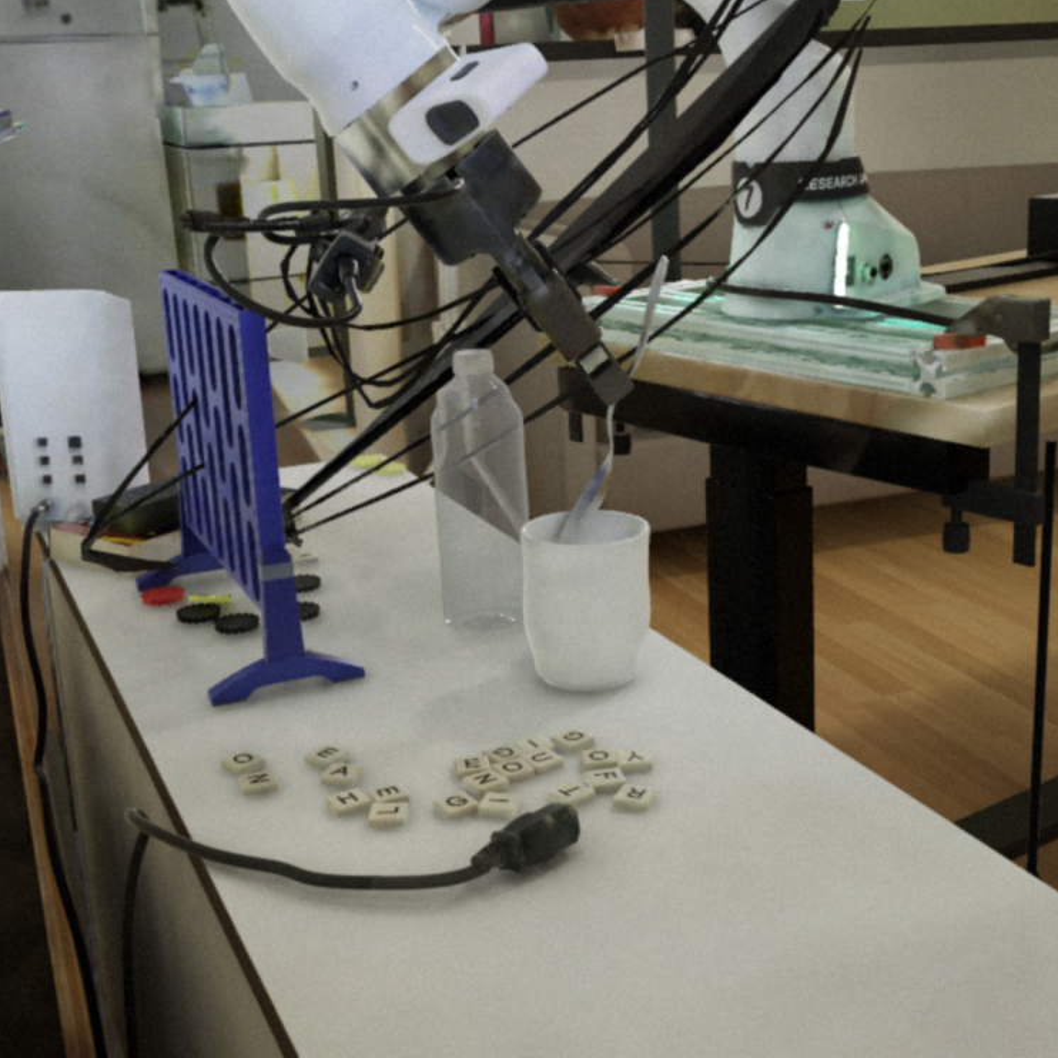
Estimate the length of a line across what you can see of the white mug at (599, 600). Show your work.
Actual size ≈ 8.0 cm
Opposite edges: (523, 600), (650, 600)
Size in pixels = 650 − 523 = 127 px
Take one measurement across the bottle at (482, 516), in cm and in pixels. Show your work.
Actual size ≈ 17.9 cm
Opposite edges: (473, 375), (490, 632)
Size in pixels = √((490 − 473)² + (632 − 375)²) = 258 px
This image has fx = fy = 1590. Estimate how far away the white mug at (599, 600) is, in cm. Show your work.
Distance = focal length × actual size ÷ size in pixels = 1590 × 8.0 ÷ 127 = 100.2 cm
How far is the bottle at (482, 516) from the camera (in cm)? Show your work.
Distance = focal length × actual size ÷ size in pixels = 1590 × 17.9 ÷ 258 = 110.3 cm
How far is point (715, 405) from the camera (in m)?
1.51
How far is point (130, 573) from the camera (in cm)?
127.4
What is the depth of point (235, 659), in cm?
108.9
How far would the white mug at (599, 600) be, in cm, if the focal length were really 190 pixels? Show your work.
Distance = focal length × actual size ÷ size in pixels = 190 × 8.0 ÷ 127 = 12.0 cm
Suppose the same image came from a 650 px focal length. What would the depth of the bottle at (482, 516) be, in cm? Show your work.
Distance = focal length × actual size ÷ size in pixels = 650 × 17.9 ÷ 258 = 45.1 cm
